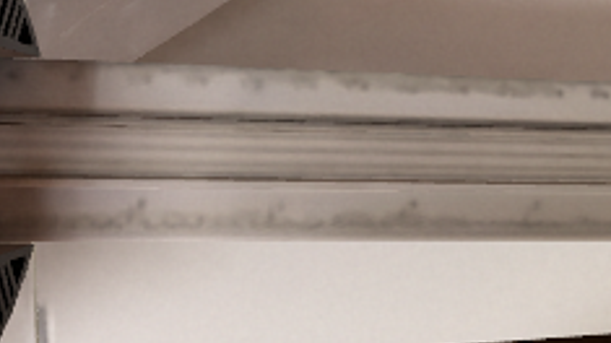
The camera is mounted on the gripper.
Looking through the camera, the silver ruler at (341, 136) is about 19.6 cm away.
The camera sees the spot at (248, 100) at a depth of 19.4 cm.
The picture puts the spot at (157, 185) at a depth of 19.0 cm.
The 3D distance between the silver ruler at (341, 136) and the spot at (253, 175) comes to 1.8 cm.
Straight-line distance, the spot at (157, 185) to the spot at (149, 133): 0.9 cm.
